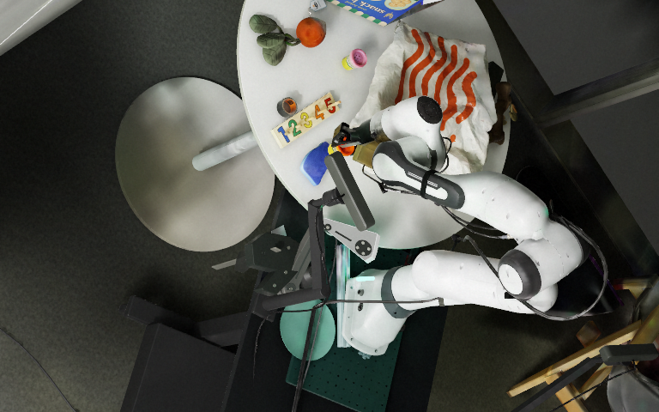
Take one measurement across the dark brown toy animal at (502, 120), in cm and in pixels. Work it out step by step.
Real size ≈ 18.0 cm
Endpoints: (499, 144), (509, 82)
Size in the image = sqrt((509 - 499)^2 + (144 - 82)^2) = 63 px
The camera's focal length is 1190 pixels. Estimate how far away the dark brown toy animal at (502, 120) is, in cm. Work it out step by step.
Depth = focal length * real size / size in the image = 1190 * 18.0 / 63 = 340.0 cm
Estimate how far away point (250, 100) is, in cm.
294.7
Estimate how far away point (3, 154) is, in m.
3.678
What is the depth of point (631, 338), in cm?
445.4
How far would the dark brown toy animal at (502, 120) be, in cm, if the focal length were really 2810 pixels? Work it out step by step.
Depth = focal length * real size / size in the image = 2810 * 18.0 / 63 = 802.9 cm
